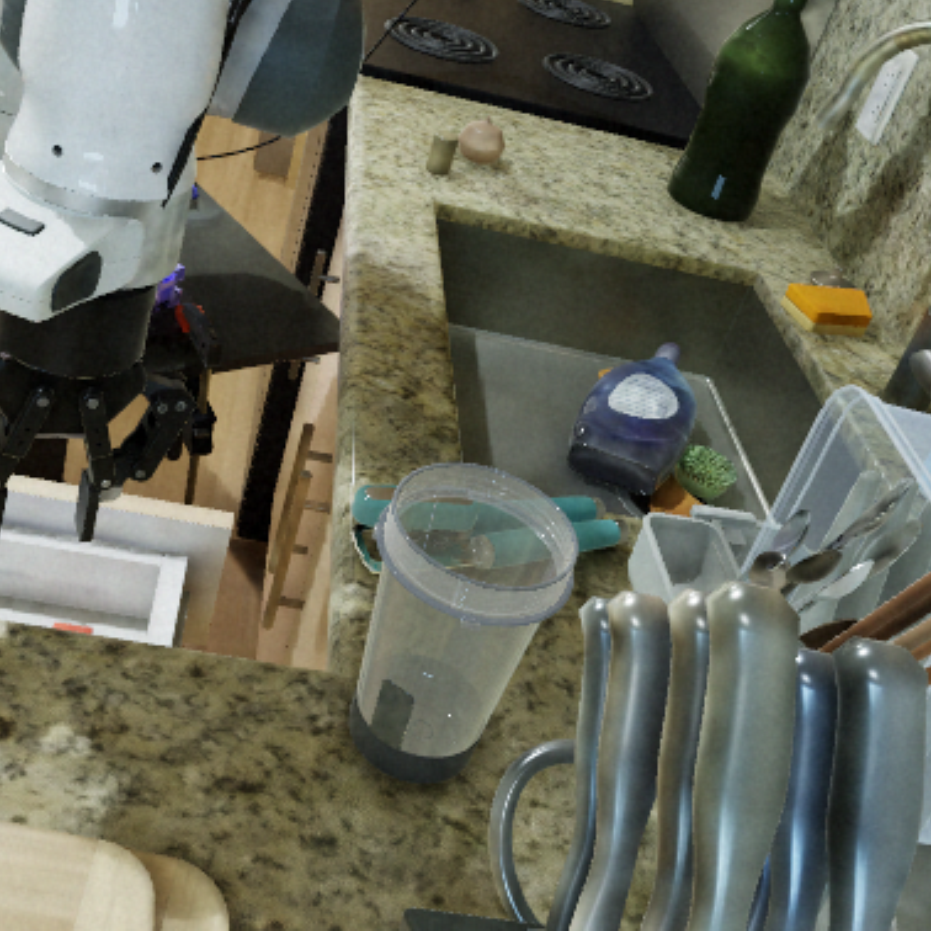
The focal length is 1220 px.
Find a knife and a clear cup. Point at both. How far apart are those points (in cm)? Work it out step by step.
Knife: at (740, 626), depth ≈ 33.9 cm
Clear cup: at (506, 538), depth ≈ 66.7 cm
Offset in the image plane ≈ 4.7 cm
Depth offset = 66.7 - 33.9 = 32.8 cm
Total distance = sqrt(offset in the image plane^2 + depth offset^2) = sqrt(4.7^2 + 32.8^2) = 33.1 cm
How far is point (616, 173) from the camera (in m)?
1.579
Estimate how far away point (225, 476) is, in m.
2.229
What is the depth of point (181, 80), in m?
0.527
